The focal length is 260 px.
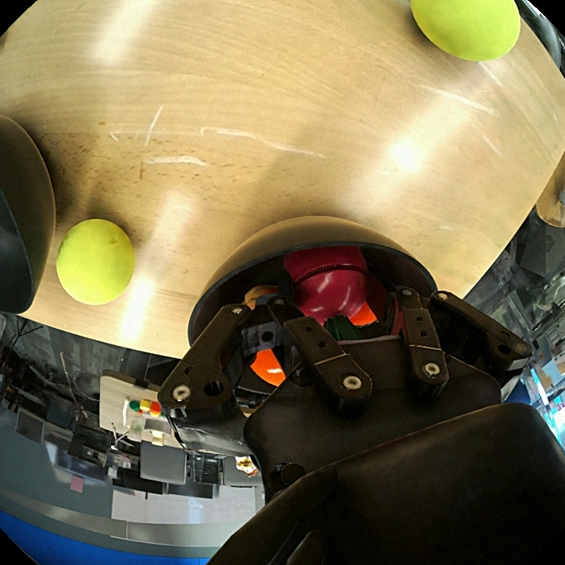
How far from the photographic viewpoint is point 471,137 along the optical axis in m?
0.13

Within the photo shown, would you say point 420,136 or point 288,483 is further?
point 420,136

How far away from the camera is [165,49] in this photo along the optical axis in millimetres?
89

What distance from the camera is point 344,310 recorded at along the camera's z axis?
0.14 metres

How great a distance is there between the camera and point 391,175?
15.2cm

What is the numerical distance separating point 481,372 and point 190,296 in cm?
21.5

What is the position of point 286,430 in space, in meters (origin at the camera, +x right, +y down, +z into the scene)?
(0.001, 0.037, 0.057)

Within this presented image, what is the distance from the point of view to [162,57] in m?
0.09

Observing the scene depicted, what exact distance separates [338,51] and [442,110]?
7.7cm

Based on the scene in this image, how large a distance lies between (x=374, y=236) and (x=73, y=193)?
0.674 feet

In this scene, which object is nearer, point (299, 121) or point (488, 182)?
point (299, 121)

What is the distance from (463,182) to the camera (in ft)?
0.50

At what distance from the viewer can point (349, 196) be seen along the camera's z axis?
16.3 cm

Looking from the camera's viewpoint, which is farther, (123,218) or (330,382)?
(123,218)

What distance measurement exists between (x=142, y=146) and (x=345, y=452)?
0.581 feet

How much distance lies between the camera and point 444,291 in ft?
0.37

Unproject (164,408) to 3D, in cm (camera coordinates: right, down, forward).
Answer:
(-3.4, 3.6, 6.2)
